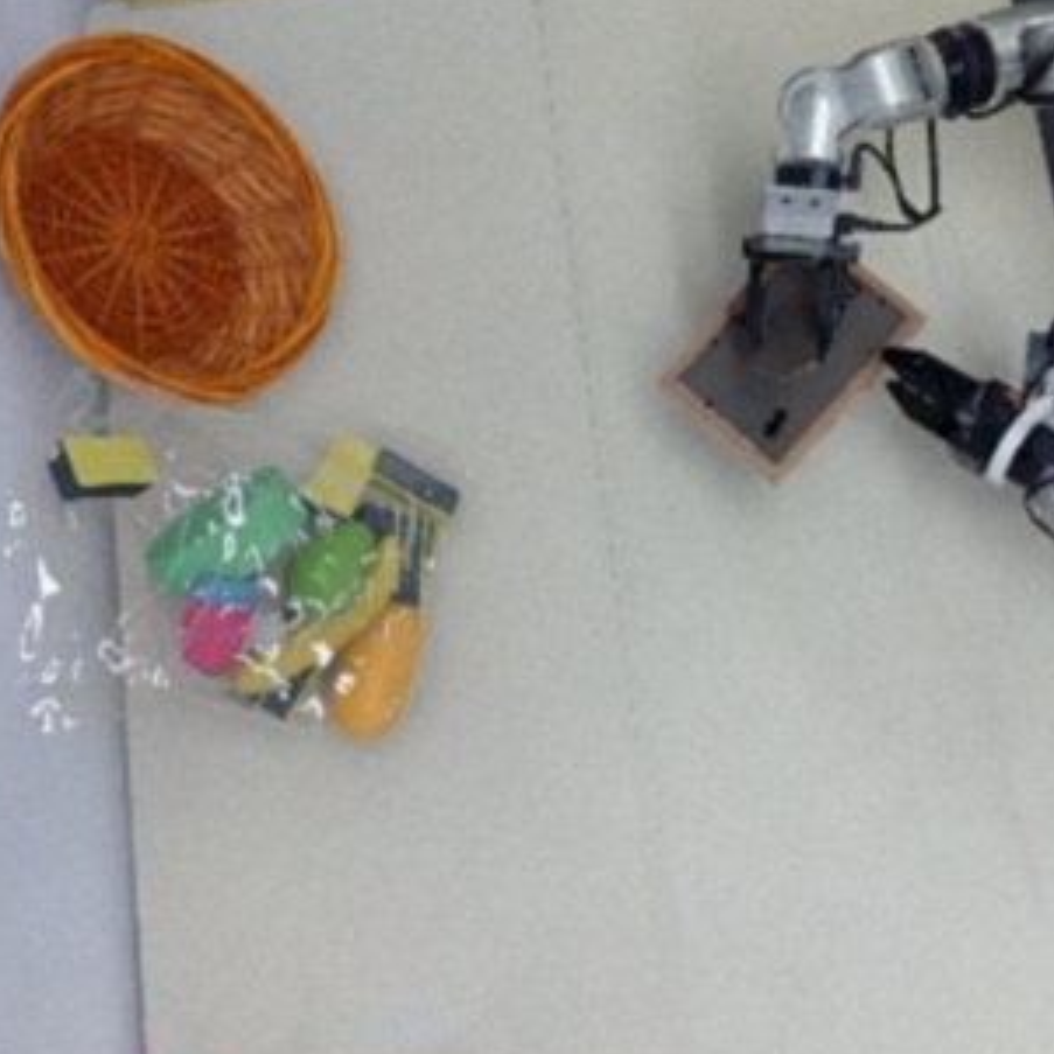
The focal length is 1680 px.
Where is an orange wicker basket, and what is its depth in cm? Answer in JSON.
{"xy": [225, 278], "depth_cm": 141.0}
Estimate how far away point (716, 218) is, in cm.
140.3
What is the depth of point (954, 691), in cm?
130.1
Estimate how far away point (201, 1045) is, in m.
1.293
